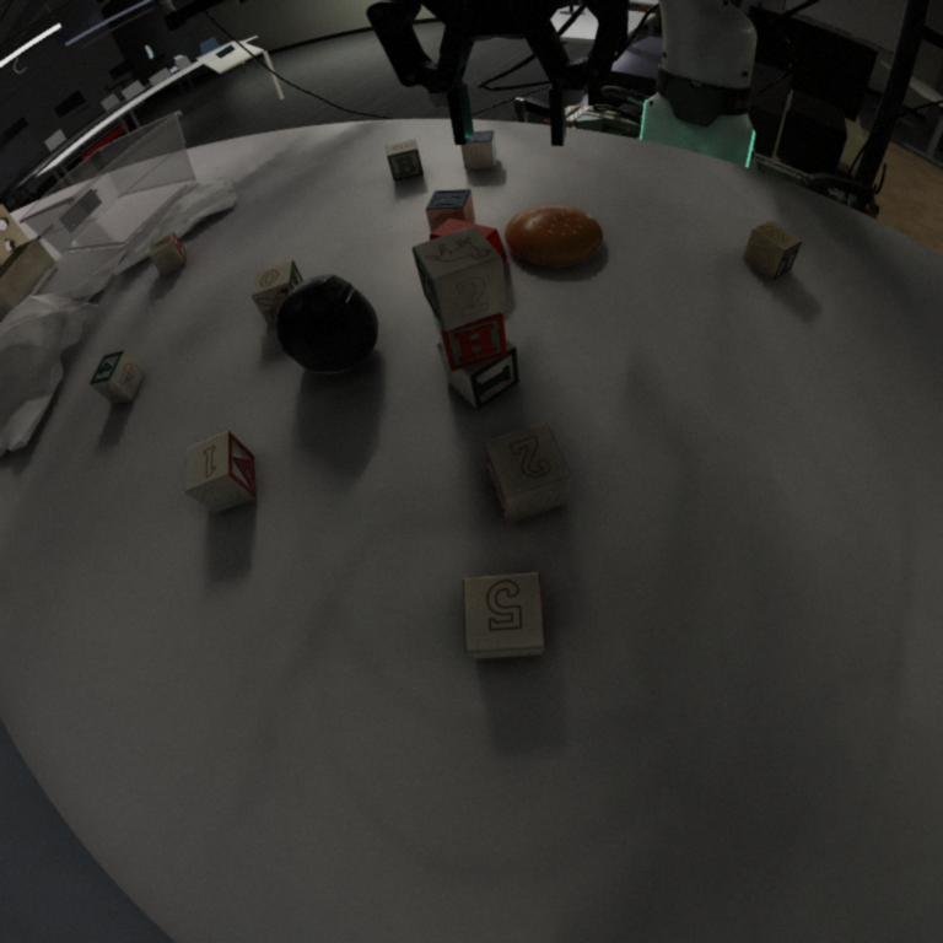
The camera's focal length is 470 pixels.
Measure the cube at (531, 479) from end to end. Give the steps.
Physical size: about 3.9 cm
Opposite edges: (515, 432), (542, 510)
Apparent size = sqrt((542 - 515)^2 + (510 - 432)^2) = 83 px
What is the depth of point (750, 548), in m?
0.20
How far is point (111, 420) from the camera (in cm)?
29.9
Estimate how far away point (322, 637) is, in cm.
20.6
